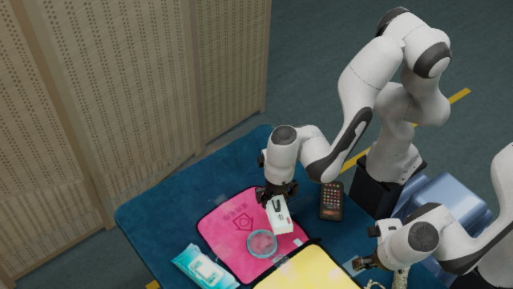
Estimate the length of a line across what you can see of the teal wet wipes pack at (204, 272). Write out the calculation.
True size ≈ 8.2 cm
Opposite edges: (196, 283), (214, 262)
Apparent size = √((214 − 196)² + (283 − 262)²) = 28 px
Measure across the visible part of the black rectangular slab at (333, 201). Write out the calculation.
True size ≈ 8.4 cm
Opposite edges: (319, 201), (343, 201)
Apparent size = 343 − 319 = 24 px
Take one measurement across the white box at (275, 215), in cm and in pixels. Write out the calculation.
True size ≈ 6.7 cm
Opposite edges: (268, 218), (288, 212)
Apparent size = √((288 − 268)² + (218 − 212)²) = 21 px
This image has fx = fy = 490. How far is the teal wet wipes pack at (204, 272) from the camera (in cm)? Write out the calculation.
Distance = focal length × true size / apparent size = 490 × 8.2 / 28 = 143.5 cm
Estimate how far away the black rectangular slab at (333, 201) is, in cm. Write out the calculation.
Distance = focal length × true size / apparent size = 490 × 8.4 / 24 = 171.5 cm
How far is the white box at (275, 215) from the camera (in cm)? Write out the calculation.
Distance = focal length × true size / apparent size = 490 × 6.7 / 21 = 156.3 cm
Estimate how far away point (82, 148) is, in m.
2.00
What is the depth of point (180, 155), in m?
2.66
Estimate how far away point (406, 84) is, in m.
1.44
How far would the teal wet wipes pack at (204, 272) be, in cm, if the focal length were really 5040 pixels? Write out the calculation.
Distance = focal length × true size / apparent size = 5040 × 8.2 / 28 = 1476.0 cm
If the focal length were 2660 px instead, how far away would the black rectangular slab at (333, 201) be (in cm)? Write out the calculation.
Distance = focal length × true size / apparent size = 2660 × 8.4 / 24 = 931.0 cm
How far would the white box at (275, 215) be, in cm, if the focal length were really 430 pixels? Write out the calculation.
Distance = focal length × true size / apparent size = 430 × 6.7 / 21 = 137.2 cm
